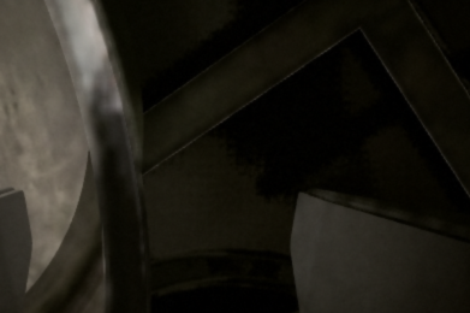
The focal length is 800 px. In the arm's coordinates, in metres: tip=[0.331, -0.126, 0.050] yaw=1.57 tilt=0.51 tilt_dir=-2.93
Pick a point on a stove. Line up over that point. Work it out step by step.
Stove: at (402, 43)
Spot straight below the gripper: (188, 143)
Offset right in the picture ≈ 0.038 m
Offset up in the picture ≈ 0.020 m
Picture right, in the arm's axes = (cos(yaw), sin(yaw)) = (cos(1.57), sin(1.57)) = (0.001, 1.000)
Picture up, in the arm's axes = (-sin(yaw), cos(yaw)) = (-1.000, 0.001)
Move = offset right × picture right + offset up × picture up = 0.038 × (0.001, 1.000) + 0.020 × (-1.000, 0.001) = (-0.020, 0.038) m
New position = tip + move = (0.331, -0.126) + (-0.020, 0.038) = (0.311, -0.088) m
Length of the move = √((-0.020)² + 0.038²) = 0.043 m
Lined up to begin with (within 0.02 m)? 0.043 ≥ 0.02, so no
